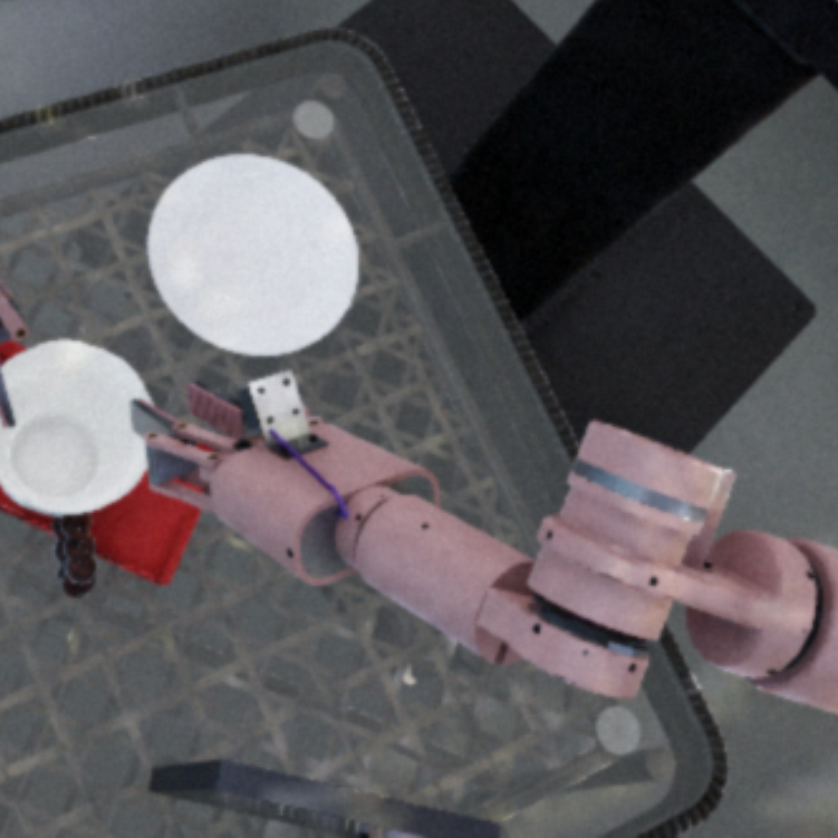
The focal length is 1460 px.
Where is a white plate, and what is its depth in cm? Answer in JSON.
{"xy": [210, 243], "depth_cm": 104.9}
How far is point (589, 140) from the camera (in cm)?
110.5
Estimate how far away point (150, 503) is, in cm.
97.4
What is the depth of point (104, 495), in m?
0.908
